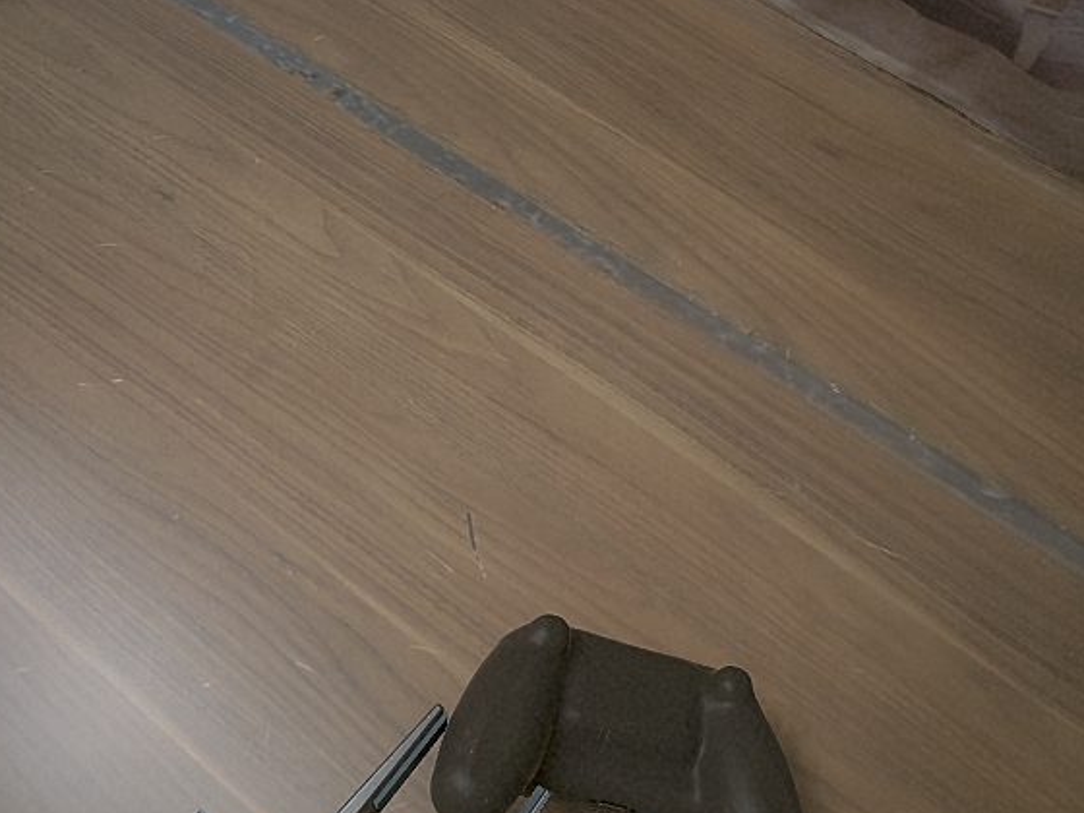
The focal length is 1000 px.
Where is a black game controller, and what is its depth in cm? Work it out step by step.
Location: (508, 744)
Endpoints: (453, 713), (795, 783)
Apparent size = √((795 − 453)² + (783 − 713)²) = 349 px
Real size ≈ 14.8 cm
Distance = focal length × real size / apparent size = 1000 × 14.8 / 349 = 42.4 cm
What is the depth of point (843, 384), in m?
0.603
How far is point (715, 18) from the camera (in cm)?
74.2
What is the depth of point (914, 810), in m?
0.491
